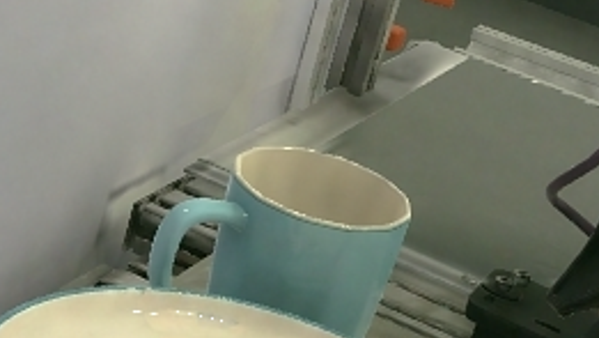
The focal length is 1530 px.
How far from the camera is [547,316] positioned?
83.8 cm

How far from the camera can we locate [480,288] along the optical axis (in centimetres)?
84.7

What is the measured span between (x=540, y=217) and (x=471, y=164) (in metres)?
0.080

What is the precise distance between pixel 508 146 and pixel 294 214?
1.695 feet

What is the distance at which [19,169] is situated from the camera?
0.775 metres

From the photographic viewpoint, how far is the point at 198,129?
975 mm

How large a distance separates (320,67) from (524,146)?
0.174 meters

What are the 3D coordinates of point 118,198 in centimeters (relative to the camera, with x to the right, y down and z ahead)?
(-10.6, 1.7, 90.3)

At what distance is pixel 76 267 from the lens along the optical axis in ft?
2.918

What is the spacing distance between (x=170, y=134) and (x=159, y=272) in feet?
0.932

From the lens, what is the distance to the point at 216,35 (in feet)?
3.084

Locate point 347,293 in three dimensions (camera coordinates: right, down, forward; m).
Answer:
(0.021, 0.054, 0.675)

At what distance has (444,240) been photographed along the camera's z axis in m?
0.945

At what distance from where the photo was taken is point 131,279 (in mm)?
821
